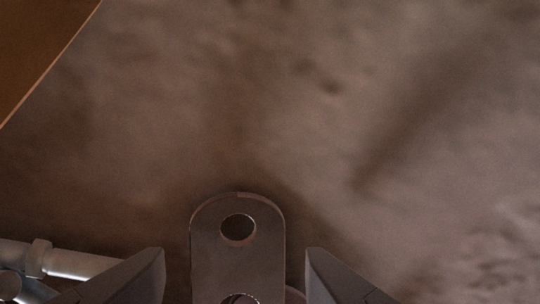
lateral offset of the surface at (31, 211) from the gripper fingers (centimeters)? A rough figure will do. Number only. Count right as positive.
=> -6
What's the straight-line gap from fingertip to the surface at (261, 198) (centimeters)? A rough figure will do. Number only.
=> 2
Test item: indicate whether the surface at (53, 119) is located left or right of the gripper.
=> left
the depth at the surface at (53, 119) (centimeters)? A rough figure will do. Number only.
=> 16
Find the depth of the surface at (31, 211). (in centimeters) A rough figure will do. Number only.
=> 18
